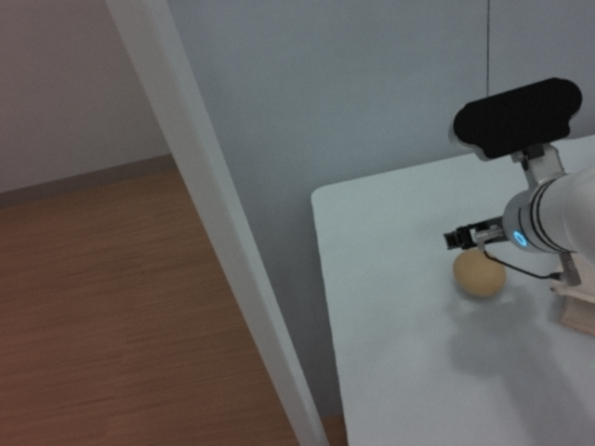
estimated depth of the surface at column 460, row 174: 2.9 feet.
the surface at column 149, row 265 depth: 6.7 feet.
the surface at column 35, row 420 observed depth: 5.3 feet.
